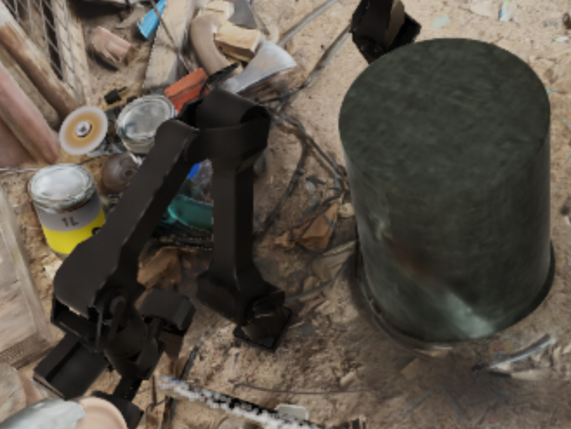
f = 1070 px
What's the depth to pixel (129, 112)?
~1.64m
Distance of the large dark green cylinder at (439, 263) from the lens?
~1.30m
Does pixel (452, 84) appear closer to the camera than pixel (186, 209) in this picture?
yep
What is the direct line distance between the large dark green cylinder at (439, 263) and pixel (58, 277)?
~0.46m
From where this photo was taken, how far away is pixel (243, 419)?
~1.38m
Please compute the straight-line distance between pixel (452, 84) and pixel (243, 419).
~0.50m
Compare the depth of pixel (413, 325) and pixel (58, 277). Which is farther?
pixel (413, 325)
